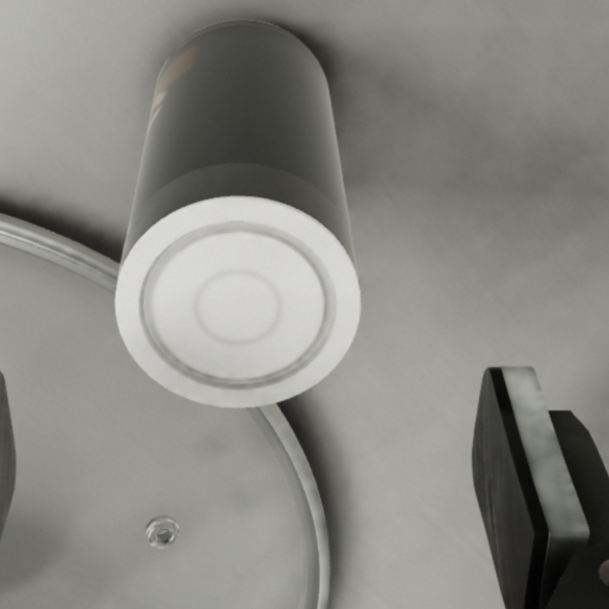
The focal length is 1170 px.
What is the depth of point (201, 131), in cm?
20.8
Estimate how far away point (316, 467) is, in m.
0.33
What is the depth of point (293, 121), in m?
0.22
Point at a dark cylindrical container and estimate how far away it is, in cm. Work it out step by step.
Location: (281, 112)
Edges: (147, 126), (334, 127)
Apparent size = sqrt((334 - 147)^2 + (127 - 126)^2) = 187 px
Real size: about 3.7 cm
Depth = focal length * real size / apparent size = 1170 * 3.7 / 187 = 23.1 cm
